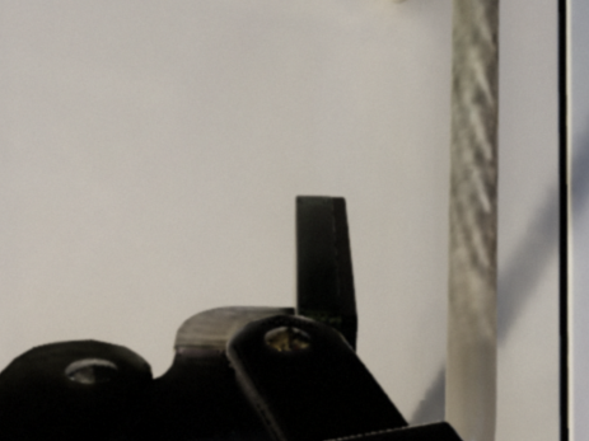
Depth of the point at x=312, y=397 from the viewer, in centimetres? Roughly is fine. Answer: Depth: 11 centimetres.
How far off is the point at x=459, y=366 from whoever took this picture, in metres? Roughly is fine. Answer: 0.20 metres.
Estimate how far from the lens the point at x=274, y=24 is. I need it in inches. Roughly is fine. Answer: I'd say 9 inches.
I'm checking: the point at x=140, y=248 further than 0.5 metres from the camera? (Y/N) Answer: N
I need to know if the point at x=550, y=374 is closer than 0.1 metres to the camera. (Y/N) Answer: N
